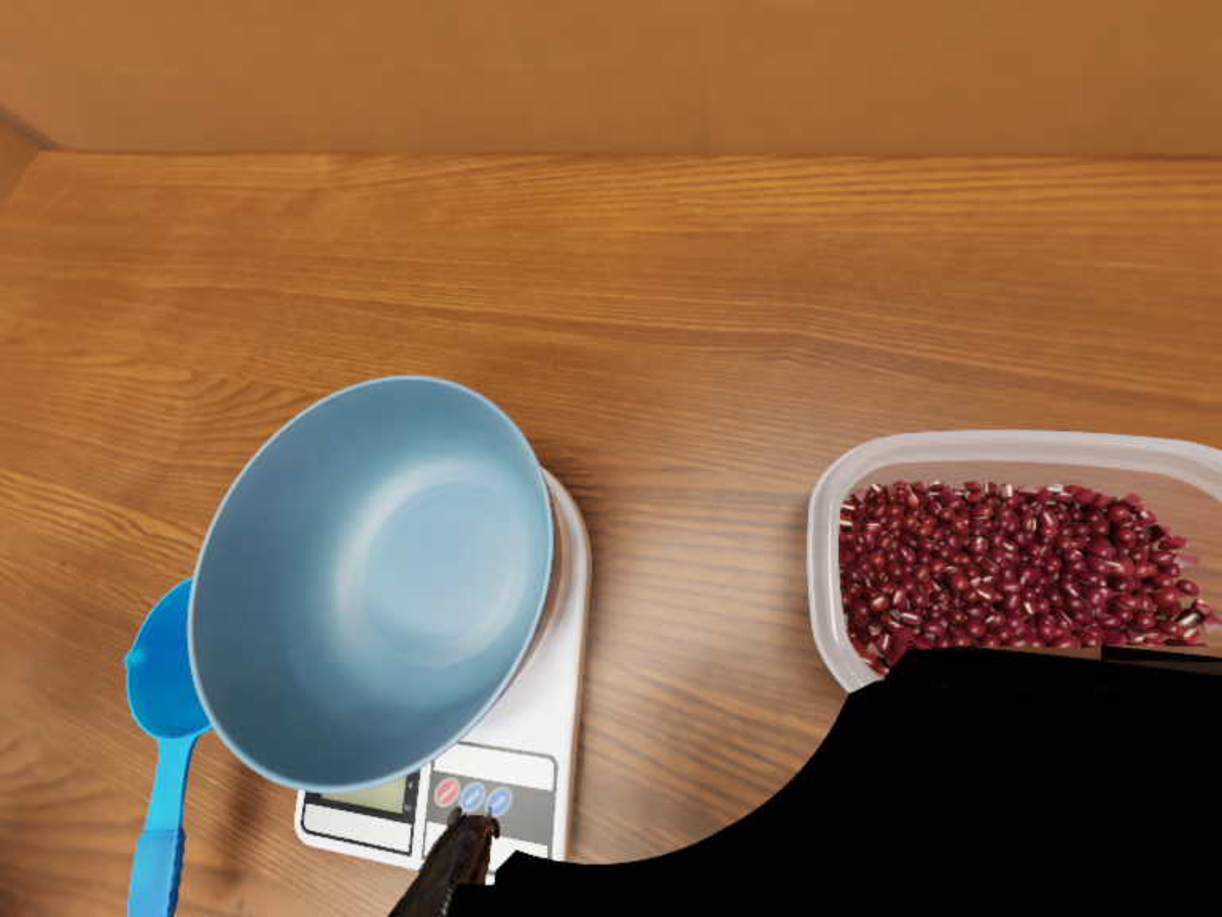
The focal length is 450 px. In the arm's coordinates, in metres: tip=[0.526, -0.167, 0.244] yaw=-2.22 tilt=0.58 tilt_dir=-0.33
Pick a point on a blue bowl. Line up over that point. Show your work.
Blue bowl: pixel (326, 674)
Spot straight below the gripper: (679, 702)
Gap right in the image ≈ -0.168 m
Gap up in the image ≈ 0.015 m
Image right, in the arm's axes = (cos(yaw), sin(yaw)) = (cos(-2.22), sin(-2.22)) = (-0.605, -0.797)
Image up, in the arm's axes = (-sin(yaw), cos(yaw)) = (0.797, -0.605)
Move = gap right × image right + gap up × image up = -0.168 × (-0.605, -0.797) + 0.015 × (0.797, -0.605) = (0.114, 0.125) m
New position = tip + move = (0.526, -0.167) + (0.114, 0.125) = (0.640, -0.042) m
Distance to move = √(0.114² + 0.125²) = 0.169 m
Already lined up (within 0.02 m)? 0.169 ≥ 0.02, so no
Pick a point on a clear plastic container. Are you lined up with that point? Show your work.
Clear plastic container: pixel (1175, 478)
Spot straight below the gripper: (679, 702)
Gap right in the image ≈ 0.197 m
Gap up in the image ≈ 0.094 m
Image right, in the arm's axes = (cos(yaw), sin(yaw)) = (cos(-2.22), sin(-2.22)) = (-0.605, -0.797)
Image up, in the arm's axes = (-sin(yaw), cos(yaw)) = (0.797, -0.605)
Move = gap right × image right + gap up × image up = 0.197 × (-0.605, -0.797) + 0.094 × (0.797, -0.605) = (-0.044, -0.214) m
New position = tip + move = (0.526, -0.167) + (-0.044, -0.214) = (0.482, -0.381) m
Distance to move = √((-0.044)² + (-0.214)²) = 0.218 m
Lined up (within 0.02 m)? 0.218 ≥ 0.02, so no
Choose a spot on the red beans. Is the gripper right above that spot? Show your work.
Red beans: pixel (1089, 503)
Spot straight below the gripper: (679, 702)
Gap right in the image ≈ 0.182 m
Gap up in the image ≈ 0.091 m
Image right, in the arm's axes = (cos(yaw), sin(yaw)) = (cos(-2.22), sin(-2.22)) = (-0.605, -0.797)
Image up, in the arm's axes = (-sin(yaw), cos(yaw)) = (0.797, -0.605)
Move = gap right × image right + gap up × image up = 0.182 × (-0.605, -0.797) + 0.091 × (0.797, -0.605) = (-0.038, -0.200) m
New position = tip + move = (0.526, -0.167) + (-0.038, -0.200) = (0.488, -0.367) m
Distance to move = √((-0.038)² + (-0.200)²) = 0.204 m
Lined up (within 0.02 m)? 0.204 ≥ 0.02, so no
